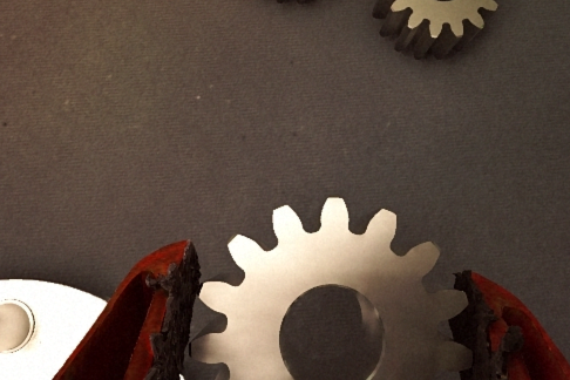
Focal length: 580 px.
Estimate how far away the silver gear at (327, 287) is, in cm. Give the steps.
Real span: about 3.9 cm
Endpoints: (199, 287), (446, 287)
Span in the image = 446 - 199 = 247 px
Depth = focal length * real span / span in the image = 580 * 3.9 / 247 = 9.2 cm
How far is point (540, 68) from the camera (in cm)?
22.1
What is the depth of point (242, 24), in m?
0.222
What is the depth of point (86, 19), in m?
0.221
